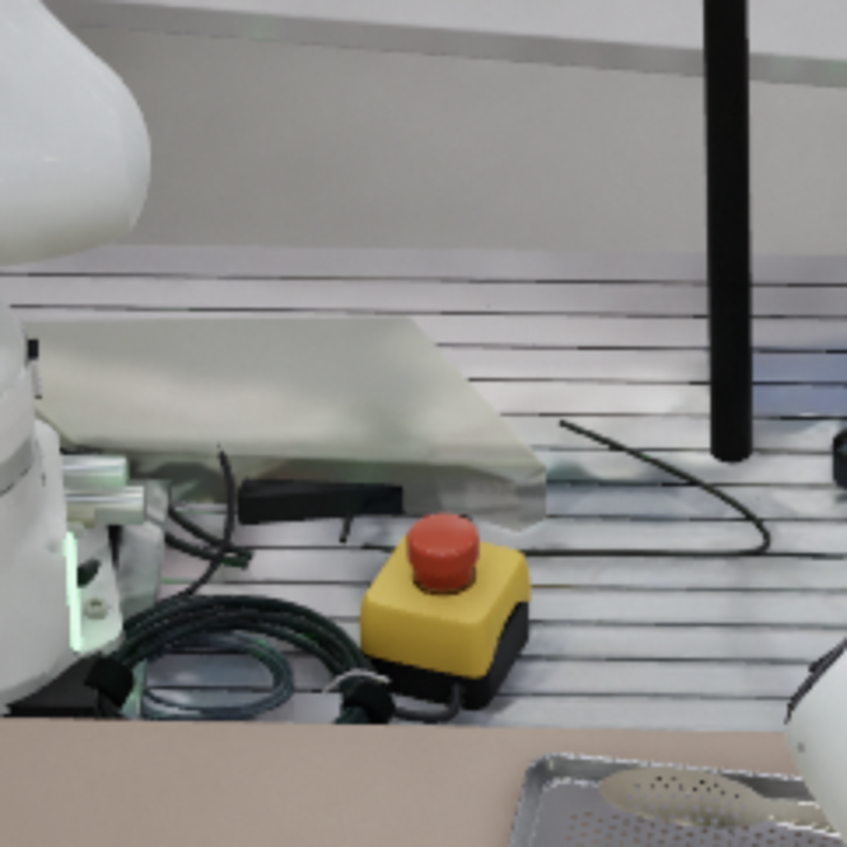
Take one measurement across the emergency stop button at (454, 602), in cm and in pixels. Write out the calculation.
Actual span ≈ 10.0 cm
Edges: (399, 696), (490, 543)
Span in pixels = √((490 − 399)² + (696 − 543)²) = 178 px
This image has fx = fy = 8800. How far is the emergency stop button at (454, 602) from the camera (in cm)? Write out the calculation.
Depth = focal length × actual span / span in pixels = 8800 × 10.0 / 178 = 494.4 cm
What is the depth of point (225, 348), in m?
5.089
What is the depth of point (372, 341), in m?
5.092
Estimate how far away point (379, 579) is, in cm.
491.6
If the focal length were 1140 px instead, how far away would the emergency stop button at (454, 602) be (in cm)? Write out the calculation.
Depth = focal length × actual span / span in pixels = 1140 × 10.0 / 178 = 64.0 cm
